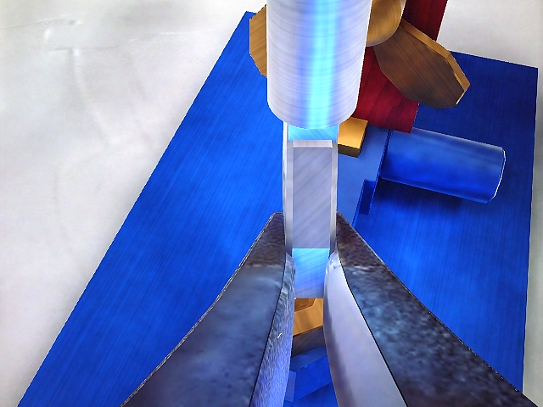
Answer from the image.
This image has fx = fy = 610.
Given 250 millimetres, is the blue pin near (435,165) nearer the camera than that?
Yes
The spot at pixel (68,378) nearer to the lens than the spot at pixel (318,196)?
No
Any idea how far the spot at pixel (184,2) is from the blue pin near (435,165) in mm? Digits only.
164
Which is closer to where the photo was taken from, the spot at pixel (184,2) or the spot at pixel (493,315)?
spot at pixel (493,315)
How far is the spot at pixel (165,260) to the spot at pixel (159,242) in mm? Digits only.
7
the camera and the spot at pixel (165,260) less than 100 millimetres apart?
No
